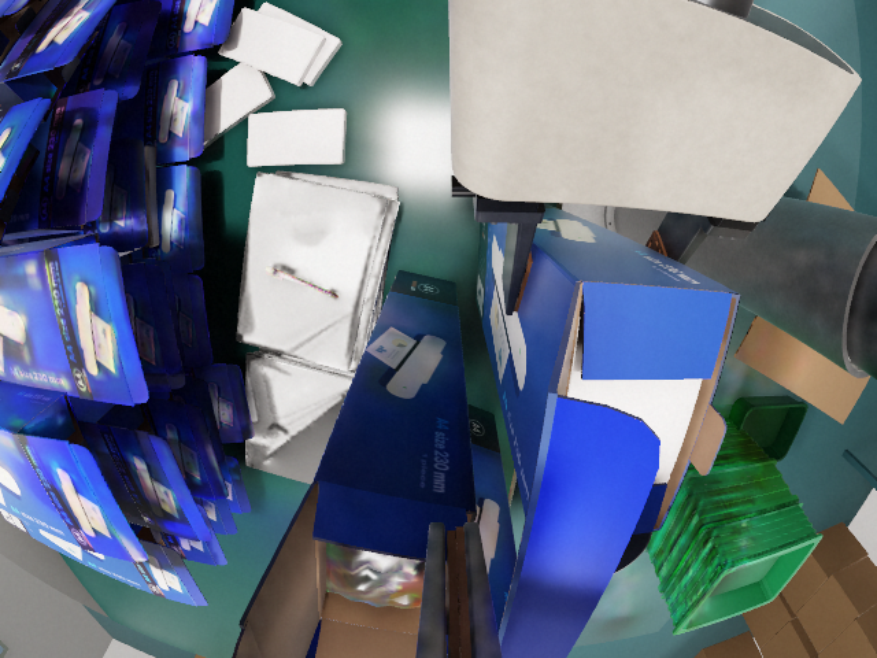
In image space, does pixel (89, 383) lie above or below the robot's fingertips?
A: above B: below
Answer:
A
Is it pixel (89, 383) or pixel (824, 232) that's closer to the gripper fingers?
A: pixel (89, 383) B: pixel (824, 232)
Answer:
A
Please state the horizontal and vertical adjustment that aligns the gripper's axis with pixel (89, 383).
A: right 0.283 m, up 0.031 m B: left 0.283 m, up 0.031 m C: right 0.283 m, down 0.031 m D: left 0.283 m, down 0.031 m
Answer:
D
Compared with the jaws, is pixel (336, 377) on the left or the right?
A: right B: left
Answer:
B
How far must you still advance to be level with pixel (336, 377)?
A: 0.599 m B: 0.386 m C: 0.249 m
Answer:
B
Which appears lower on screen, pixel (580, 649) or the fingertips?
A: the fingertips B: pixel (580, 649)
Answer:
B
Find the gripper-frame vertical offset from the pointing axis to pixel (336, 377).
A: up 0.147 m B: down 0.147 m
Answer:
B
